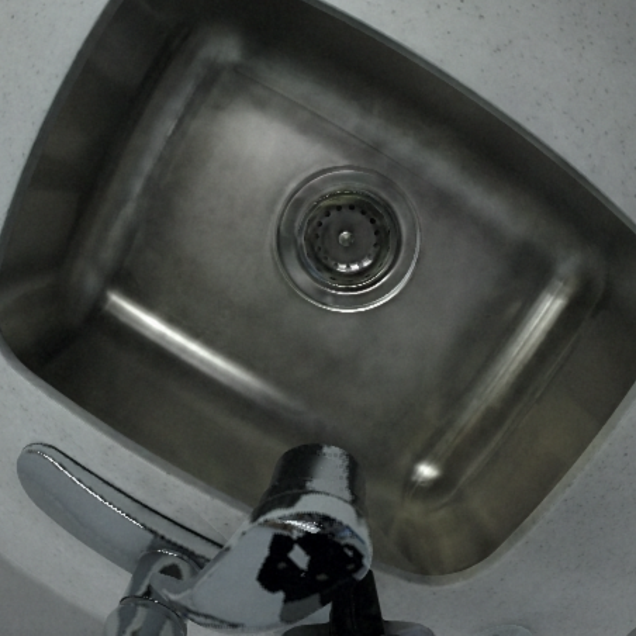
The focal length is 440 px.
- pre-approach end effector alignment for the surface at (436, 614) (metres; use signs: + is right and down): 0.071, 0.132
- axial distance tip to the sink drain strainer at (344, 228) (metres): 0.257
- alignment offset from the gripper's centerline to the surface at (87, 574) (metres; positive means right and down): -0.202, 0.114
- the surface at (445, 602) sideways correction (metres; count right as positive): 0.075
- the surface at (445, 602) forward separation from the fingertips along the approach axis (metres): 0.169
